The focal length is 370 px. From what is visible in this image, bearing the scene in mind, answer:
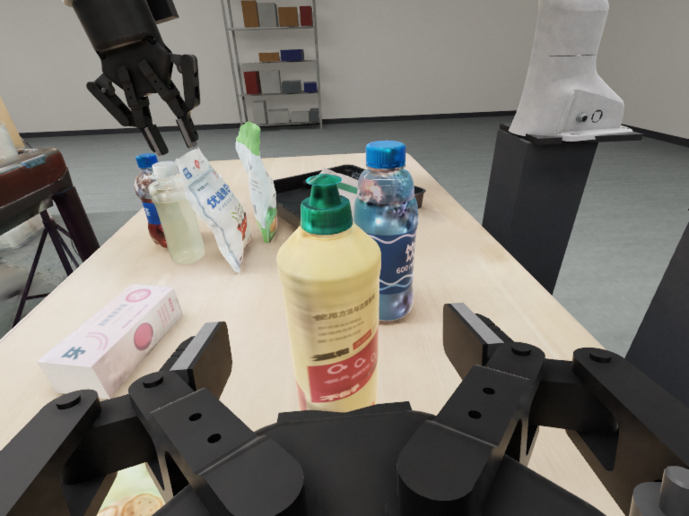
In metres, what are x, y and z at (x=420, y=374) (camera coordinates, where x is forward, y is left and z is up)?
(0.373, -0.077, -0.119)

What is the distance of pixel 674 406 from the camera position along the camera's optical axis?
77 millimetres

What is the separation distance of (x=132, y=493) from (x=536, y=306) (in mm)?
456

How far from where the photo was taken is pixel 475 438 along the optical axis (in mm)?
63

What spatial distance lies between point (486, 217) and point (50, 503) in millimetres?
946

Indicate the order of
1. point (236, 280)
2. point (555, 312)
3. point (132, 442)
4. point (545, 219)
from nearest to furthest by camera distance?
1. point (132, 442)
2. point (555, 312)
3. point (236, 280)
4. point (545, 219)

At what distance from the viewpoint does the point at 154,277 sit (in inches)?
21.91

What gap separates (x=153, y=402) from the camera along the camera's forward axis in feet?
0.29

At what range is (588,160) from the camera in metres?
0.73

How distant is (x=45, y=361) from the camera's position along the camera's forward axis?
0.34m

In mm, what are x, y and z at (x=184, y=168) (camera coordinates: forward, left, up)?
(500, 219, 122)

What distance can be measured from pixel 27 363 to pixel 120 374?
130 mm

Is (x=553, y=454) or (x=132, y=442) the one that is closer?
(x=132, y=442)

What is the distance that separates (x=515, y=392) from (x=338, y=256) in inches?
4.87

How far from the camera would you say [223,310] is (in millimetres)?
478

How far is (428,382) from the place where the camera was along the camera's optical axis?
0.36 m

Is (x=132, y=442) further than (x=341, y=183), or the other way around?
(x=341, y=183)
